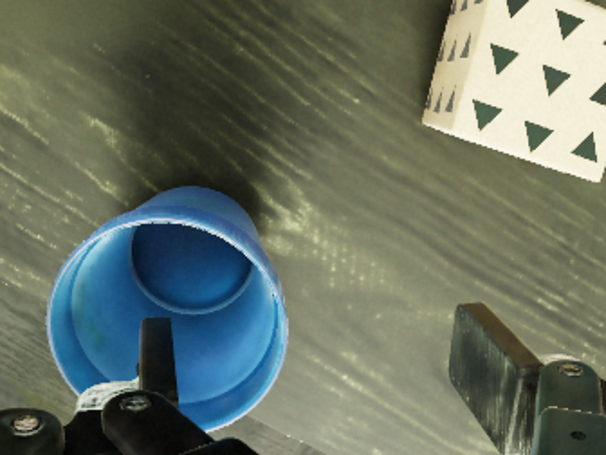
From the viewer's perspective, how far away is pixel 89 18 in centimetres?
26.0

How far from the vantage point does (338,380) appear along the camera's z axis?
1.011 ft

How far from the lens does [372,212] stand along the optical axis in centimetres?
28.8

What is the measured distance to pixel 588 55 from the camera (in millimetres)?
216

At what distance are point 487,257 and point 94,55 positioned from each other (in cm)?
18.4

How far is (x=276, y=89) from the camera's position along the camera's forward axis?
0.272 metres

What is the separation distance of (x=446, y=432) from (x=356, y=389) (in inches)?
2.02

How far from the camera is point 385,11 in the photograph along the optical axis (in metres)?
0.266

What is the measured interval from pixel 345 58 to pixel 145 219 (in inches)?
4.51

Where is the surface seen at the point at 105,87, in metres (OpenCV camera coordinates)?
(-0.078, -0.056, 0.268)

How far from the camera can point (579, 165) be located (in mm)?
224

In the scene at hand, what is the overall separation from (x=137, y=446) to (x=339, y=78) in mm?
198

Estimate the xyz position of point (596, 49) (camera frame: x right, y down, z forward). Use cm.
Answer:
(9.9, -5.8, 21.5)

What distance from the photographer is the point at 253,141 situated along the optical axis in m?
0.277

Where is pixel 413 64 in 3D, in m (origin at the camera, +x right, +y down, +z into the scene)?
(0.045, -0.064, 0.272)

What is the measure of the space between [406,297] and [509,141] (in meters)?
0.098

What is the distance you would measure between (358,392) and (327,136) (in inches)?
4.57

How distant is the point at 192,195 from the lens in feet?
0.817
